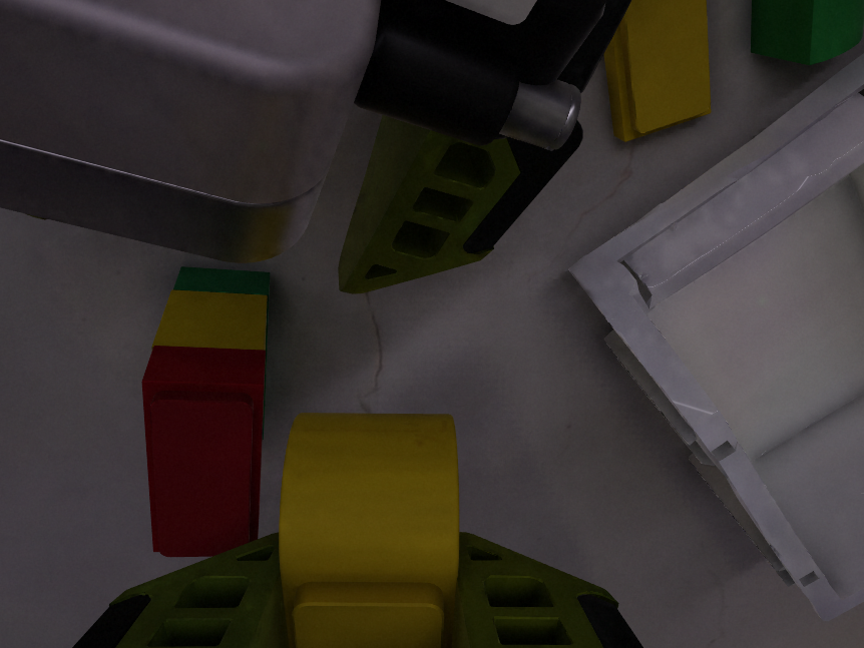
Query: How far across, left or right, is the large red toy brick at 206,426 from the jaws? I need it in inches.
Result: Maybe 1.9 in to the left.
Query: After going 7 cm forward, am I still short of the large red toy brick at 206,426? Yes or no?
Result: no
